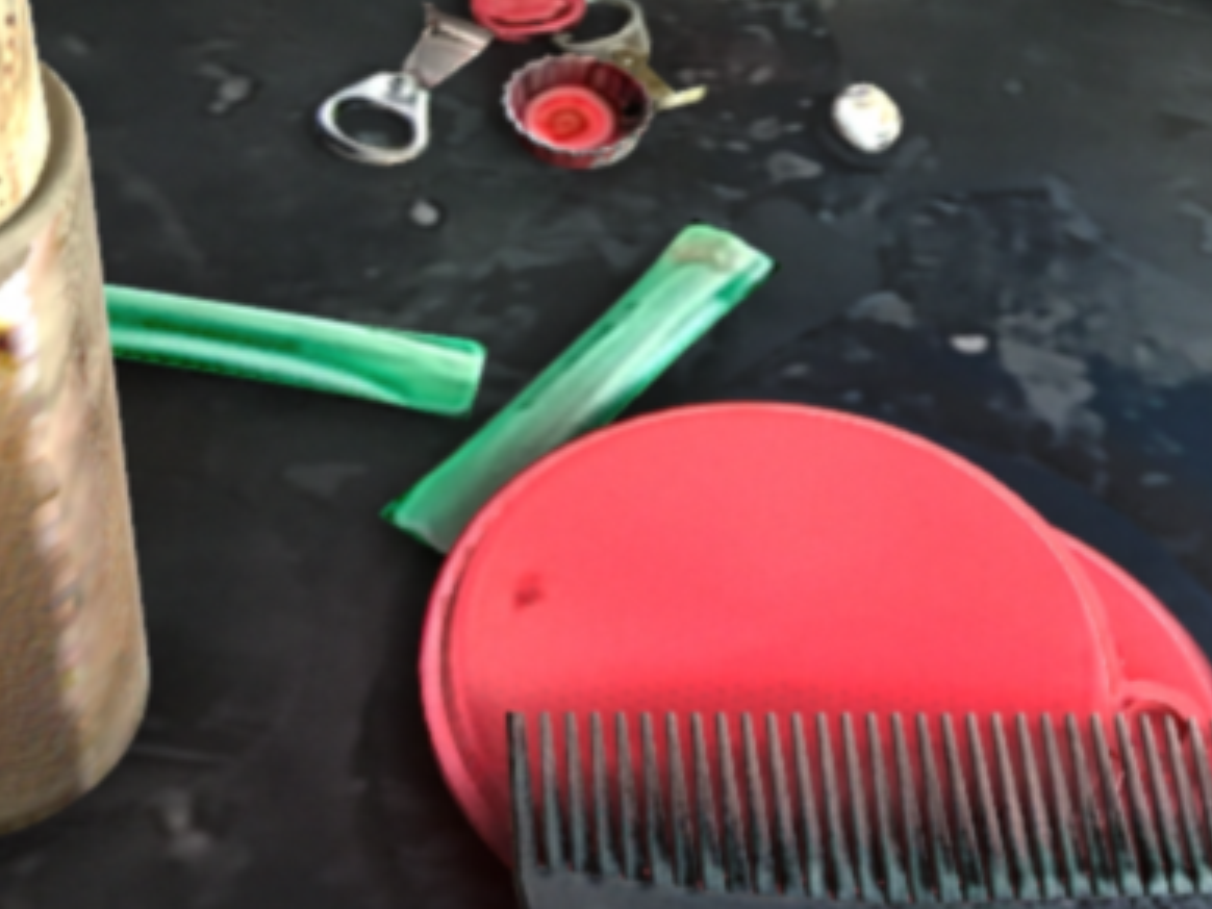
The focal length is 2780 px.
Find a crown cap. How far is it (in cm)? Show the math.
Position in the image: (573, 117)
Edge pixels: (506, 110), (652, 110)
Apparent size = 652 - 506 = 146 px
True size: about 2.5 cm
Depth = focal length * true size / apparent size = 2780 * 2.5 / 146 = 47.6 cm
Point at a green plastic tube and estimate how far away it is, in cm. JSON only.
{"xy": [591, 401], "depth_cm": 42.2}
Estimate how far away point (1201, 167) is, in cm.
49.3
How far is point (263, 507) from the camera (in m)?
0.407
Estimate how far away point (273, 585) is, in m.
0.397
